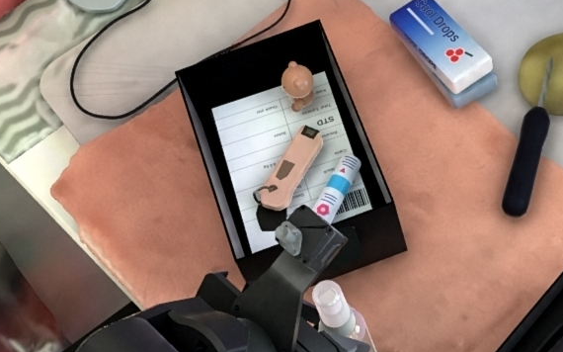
I'd like the distance from the camera to the point at x=266, y=3. Round it.

1.09 meters.

The point at x=266, y=3 from the point at x=105, y=189, distance? Round it.

0.21 meters.

Identify whichever of the point at x=489, y=251 and the point at x=7, y=108 lies farther from the camera.

The point at x=7, y=108.

From where this photo was taken, how far away is the point at x=77, y=13? Round it.

1.13 meters.

Find the distance between the point at x=105, y=189 and the camera. Round it.

1.02 meters.

dist the point at x=489, y=251 to the point at x=77, y=13? Round it.

0.43 meters.

distance from the point at x=64, y=183 to the point at x=178, y=221? Round it.

0.10 meters.

